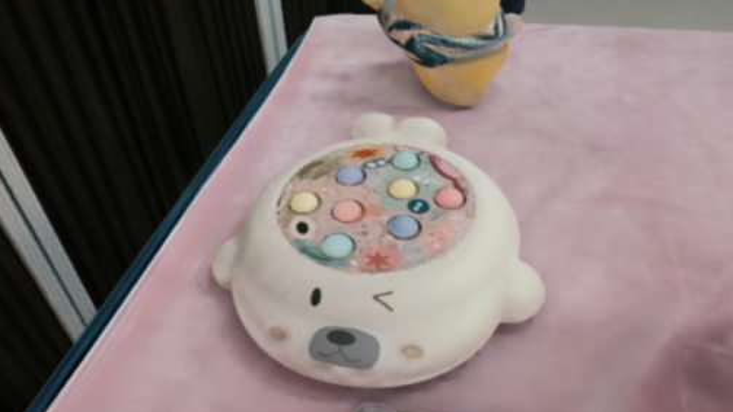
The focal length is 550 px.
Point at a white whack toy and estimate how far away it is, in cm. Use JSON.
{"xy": [392, 256], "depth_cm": 35.6}
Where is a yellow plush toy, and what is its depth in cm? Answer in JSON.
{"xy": [433, 0], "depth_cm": 53.7}
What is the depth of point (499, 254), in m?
0.37
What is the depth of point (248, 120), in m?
0.59
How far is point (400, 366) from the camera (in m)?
0.32
